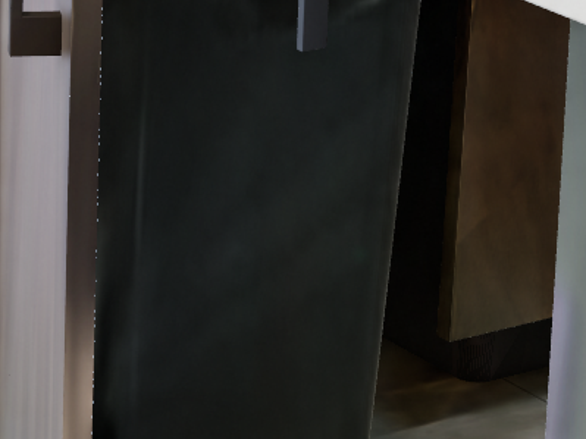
The open cabinet door @ [60, 66] is at a depth of 210 centimetres.
The range from the camera to point [520, 216] is 288 centimetres.
From the viewpoint of this photo, point [335, 153] is 268 centimetres away.
